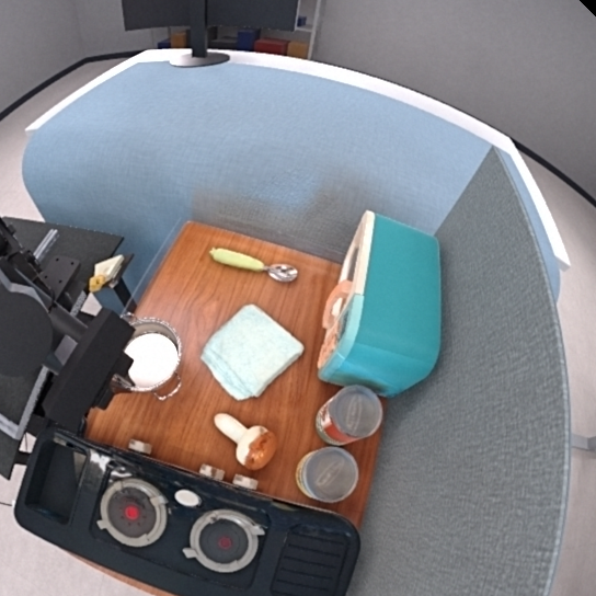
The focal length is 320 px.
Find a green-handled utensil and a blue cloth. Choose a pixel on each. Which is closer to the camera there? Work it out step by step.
Green-handled utensil: pixel (237, 259), depth ≈ 50.1 cm
Blue cloth: pixel (248, 354), depth ≈ 44.5 cm
Depths: 44.5 < 50.1
Answer: blue cloth
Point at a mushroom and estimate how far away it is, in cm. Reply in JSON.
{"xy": [248, 442], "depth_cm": 36.0}
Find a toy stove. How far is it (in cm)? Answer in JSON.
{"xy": [134, 508], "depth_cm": 30.8}
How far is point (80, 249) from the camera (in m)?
0.55
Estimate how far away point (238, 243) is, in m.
0.53
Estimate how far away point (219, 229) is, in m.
0.54
